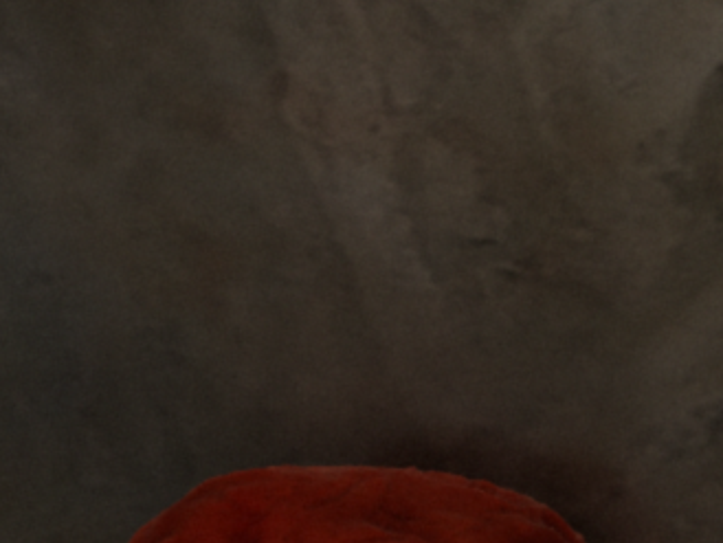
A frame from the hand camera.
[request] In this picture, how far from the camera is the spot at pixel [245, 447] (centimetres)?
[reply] 17.7 centimetres.
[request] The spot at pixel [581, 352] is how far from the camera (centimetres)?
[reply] 15.8 centimetres.
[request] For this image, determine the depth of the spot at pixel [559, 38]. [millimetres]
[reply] 163 millimetres.
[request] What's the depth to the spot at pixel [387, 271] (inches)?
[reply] 6.7 inches.
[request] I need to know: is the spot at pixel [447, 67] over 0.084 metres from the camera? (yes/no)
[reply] Yes.
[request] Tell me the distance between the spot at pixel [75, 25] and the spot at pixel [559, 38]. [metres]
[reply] 0.090 metres.
